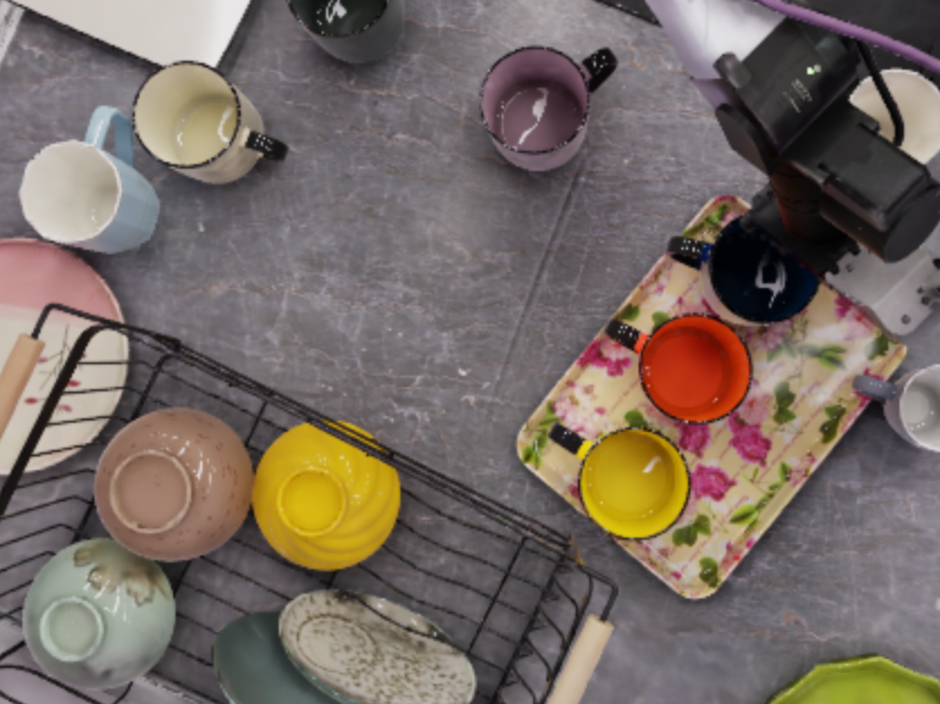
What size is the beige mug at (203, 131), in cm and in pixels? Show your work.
Real span ≈ 11.1 cm
Edge pixels: (148, 76), (244, 173)
Apparent span = sqrt((244 - 148)^2 + (173 - 76)^2) = 136 px
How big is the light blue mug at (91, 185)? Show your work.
Real span ≈ 9.1 cm
Edge pixels: (22, 210), (134, 171)
Apparent span = sqrt((134 - 22)^2 + (210 - 171)^2) = 119 px
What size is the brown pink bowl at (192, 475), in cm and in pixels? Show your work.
Real span ≈ 12.4 cm
Edge pixels: (101, 521), (244, 449)
Apparent span = sqrt((244 - 101)^2 + (521 - 449)^2) = 160 px
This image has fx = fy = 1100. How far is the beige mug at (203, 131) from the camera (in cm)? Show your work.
Depth = focal length * real span / apparent span = 1100 * 11.1 / 136 = 89.8 cm
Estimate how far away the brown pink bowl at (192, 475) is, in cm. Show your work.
Depth = focal length * real span / apparent span = 1100 * 12.4 / 160 = 85.2 cm
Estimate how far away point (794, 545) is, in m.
0.942
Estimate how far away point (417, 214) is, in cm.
97.4
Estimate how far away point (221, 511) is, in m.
0.892
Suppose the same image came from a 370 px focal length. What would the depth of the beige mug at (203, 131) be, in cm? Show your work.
Depth = focal length * real span / apparent span = 370 * 11.1 / 136 = 30.2 cm
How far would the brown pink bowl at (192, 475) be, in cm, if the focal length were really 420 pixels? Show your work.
Depth = focal length * real span / apparent span = 420 * 12.4 / 160 = 32.5 cm
